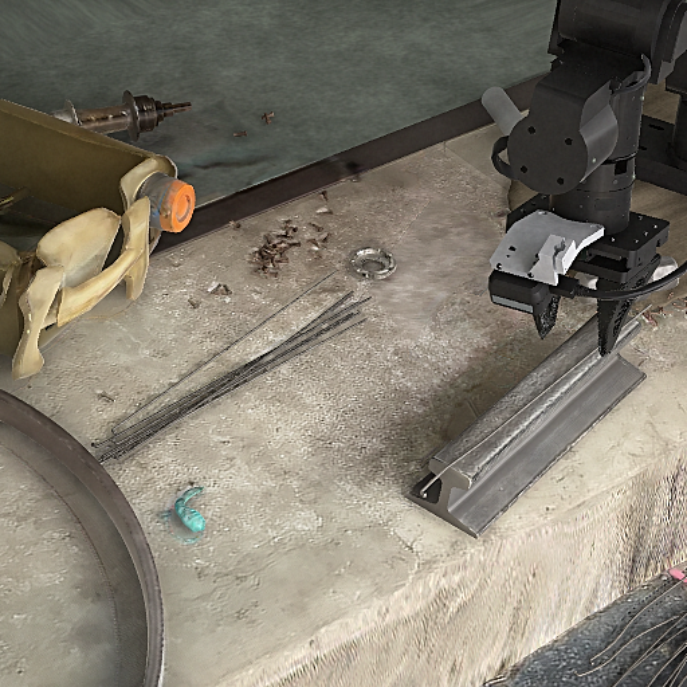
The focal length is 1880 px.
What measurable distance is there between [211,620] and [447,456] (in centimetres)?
20.4

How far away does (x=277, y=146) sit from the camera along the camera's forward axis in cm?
172.3

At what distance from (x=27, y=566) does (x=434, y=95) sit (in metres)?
0.711

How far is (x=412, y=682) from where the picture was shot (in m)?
1.344

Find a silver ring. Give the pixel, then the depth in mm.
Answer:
(388,262), 1583 mm

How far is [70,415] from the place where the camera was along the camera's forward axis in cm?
141.9

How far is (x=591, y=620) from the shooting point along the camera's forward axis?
1451mm

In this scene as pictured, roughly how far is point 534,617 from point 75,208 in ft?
1.737

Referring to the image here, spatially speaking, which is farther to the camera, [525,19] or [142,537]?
[525,19]

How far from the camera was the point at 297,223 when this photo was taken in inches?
63.93

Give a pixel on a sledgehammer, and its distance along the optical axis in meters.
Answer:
[505, 106], 1.732 meters

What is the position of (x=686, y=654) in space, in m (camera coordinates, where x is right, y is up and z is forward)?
(0.260, -0.235, 1.422)

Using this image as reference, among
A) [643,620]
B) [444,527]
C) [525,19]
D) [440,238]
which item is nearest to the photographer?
[444,527]

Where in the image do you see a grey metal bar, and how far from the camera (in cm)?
[578, 401], 145.5 cm

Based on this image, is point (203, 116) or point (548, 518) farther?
point (203, 116)

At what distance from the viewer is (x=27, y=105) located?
1760 mm

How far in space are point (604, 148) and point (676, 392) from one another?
0.313 metres

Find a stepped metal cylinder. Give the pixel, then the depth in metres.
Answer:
(122, 116), 1.693 metres

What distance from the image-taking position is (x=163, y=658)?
1.243 m

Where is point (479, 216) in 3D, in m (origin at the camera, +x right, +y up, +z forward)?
(0.119, 0.111, 1.648)

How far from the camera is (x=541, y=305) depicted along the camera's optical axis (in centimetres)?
128.2
